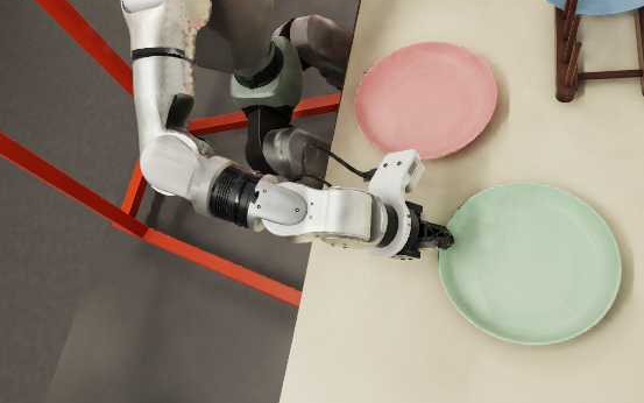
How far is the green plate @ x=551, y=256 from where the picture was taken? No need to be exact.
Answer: 60 centimetres
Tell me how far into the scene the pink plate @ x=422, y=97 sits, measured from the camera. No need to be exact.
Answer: 74 centimetres
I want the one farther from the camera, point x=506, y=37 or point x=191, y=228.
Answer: point x=191, y=228
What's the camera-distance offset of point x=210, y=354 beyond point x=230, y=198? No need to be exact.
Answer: 98 centimetres
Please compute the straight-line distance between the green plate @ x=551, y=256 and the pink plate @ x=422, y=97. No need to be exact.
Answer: 28 centimetres
